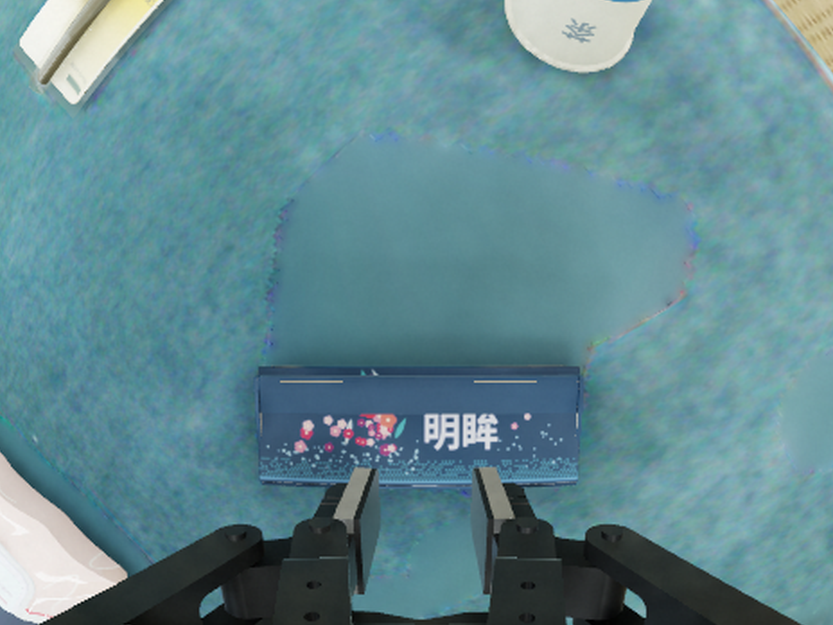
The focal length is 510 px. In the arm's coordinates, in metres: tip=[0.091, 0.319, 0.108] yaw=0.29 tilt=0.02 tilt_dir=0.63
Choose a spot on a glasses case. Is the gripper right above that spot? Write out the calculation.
Glasses case: pixel (381, 403)
Where the gripper would land: (424, 423)
Offset right in the picture ~ -0.019 m
Offset up in the picture ~ 0.010 m
Picture right, in the arm's axes = (cos(yaw), sin(yaw)) = (cos(0.29), sin(0.29)) = (0.958, 0.286)
Picture up, in the arm's axes = (-sin(yaw), cos(yaw)) = (-0.286, 0.958)
Move = offset right * picture right + offset up * picture up = -0.019 * (0.958, 0.286) + 0.010 * (-0.286, 0.958) = (-0.021, 0.004) m
New position = tip + move = (0.091, 0.319) + (-0.021, 0.004) = (0.070, 0.323) m
Length of the move = sqrt((-0.021)**2 + 0.004**2) = 0.021 m
Lined up (within 0.02 m)? 0.021 >= 0.02, so no
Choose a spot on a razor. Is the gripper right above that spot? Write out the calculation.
Razor: pixel (76, 47)
Where the gripper would land: (424, 423)
Offset right in the picture ~ -0.205 m
Offset up in the picture ~ 0.218 m
Picture right, in the arm's axes = (cos(yaw), sin(yaw)) = (cos(0.29), sin(0.29)) = (0.958, 0.286)
Picture up, in the arm's axes = (-sin(yaw), cos(yaw)) = (-0.286, 0.958)
Move = offset right * picture right + offset up * picture up = -0.205 * (0.958, 0.286) + 0.218 * (-0.286, 0.958) = (-0.259, 0.150) m
New position = tip + move = (0.091, 0.319) + (-0.259, 0.150) = (-0.168, 0.469) m
Length of the move = sqrt((-0.259)**2 + 0.150**2) = 0.299 m
Lined up (within 0.02 m)? 0.299 >= 0.02, so no
